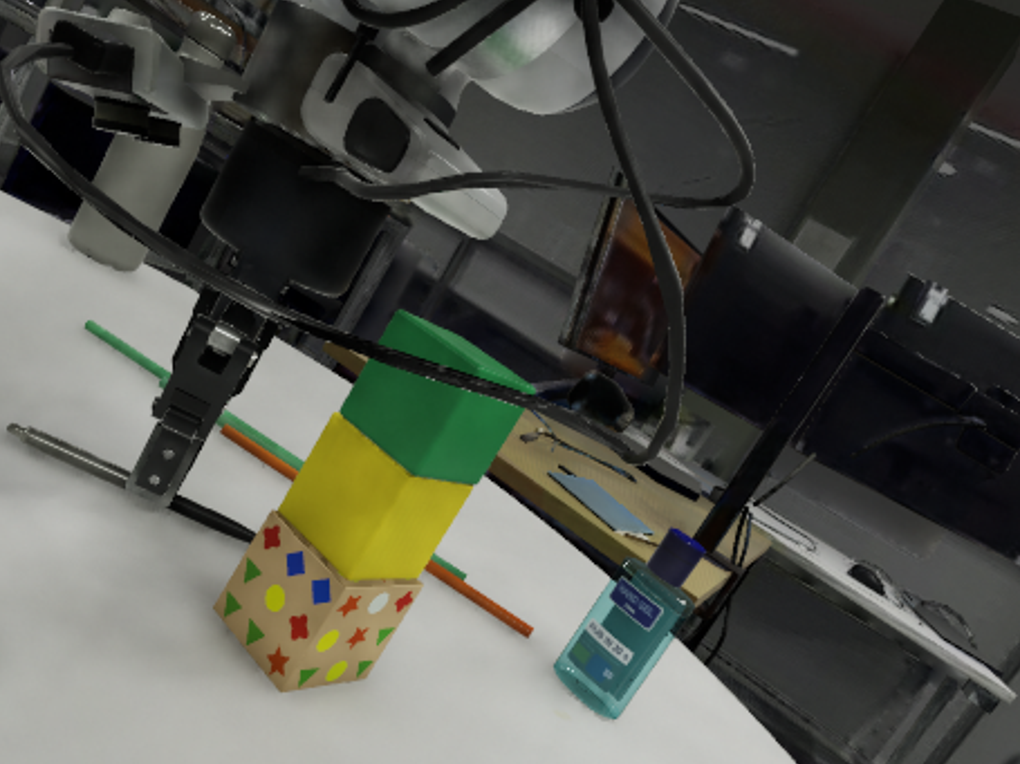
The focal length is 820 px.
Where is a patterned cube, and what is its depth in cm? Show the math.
Position in the image: (288, 574)
Edge pixels: (235, 568), (380, 655)
Span in pixels = √((380 − 235)² + (655 − 568)²) = 169 px
Real span ≈ 7.5 cm
Distance from the camera = focal length × real span ÷ span in pixels = 820 × 7.5 ÷ 169 = 36.4 cm
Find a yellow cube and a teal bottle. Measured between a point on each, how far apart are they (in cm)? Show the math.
Yellow cube: pixel (409, 523), depth ≈ 33.4 cm
Teal bottle: pixel (592, 668), depth ≈ 48.1 cm
Gap across the image ≈ 13.8 cm
Depth gap = 48.1 − 33.4 = 14.7 cm
Distance = √(gap across the image² + depth gap²) = √(13.8² + 14.7²) = 20.2 cm
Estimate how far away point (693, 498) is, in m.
1.800
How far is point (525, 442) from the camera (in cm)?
122.8
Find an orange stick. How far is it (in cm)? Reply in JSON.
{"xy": [521, 630], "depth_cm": 52.4}
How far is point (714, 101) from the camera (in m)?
0.272
